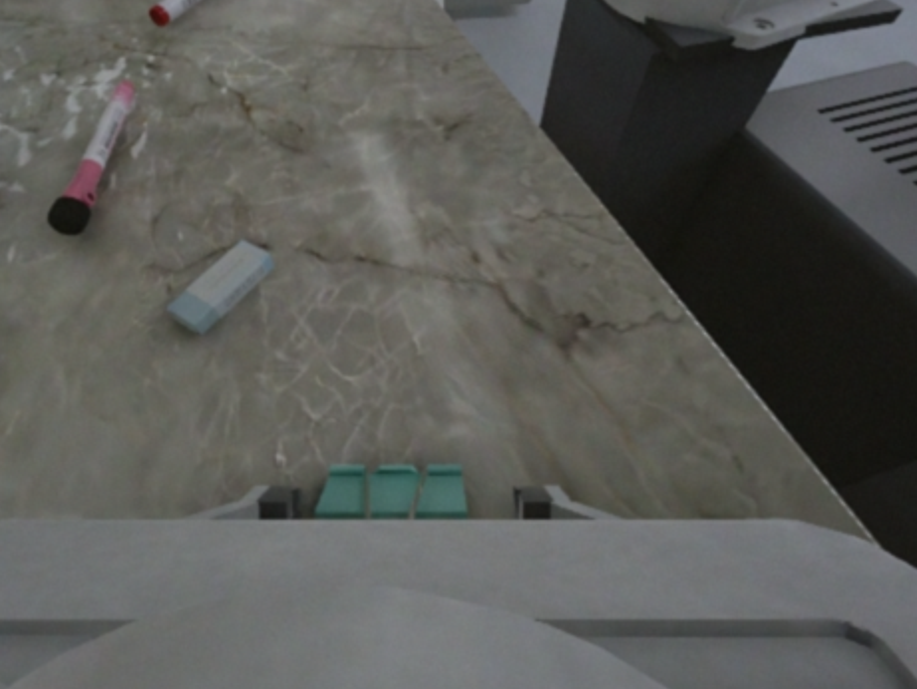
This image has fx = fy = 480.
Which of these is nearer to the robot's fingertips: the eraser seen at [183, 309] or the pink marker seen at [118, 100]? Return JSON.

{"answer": "eraser"}

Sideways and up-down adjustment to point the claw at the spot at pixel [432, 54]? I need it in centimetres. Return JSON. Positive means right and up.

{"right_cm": 1.1, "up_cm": 26.0}

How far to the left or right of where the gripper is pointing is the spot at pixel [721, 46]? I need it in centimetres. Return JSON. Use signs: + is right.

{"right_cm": 22.7}

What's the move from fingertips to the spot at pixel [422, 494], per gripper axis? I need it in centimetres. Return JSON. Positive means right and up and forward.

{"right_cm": 0.5, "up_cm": 0.2, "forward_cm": 0.6}

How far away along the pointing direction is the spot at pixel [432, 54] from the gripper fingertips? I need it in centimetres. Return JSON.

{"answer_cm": 20.4}

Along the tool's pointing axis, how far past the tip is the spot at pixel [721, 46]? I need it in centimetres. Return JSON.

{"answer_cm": 20.2}

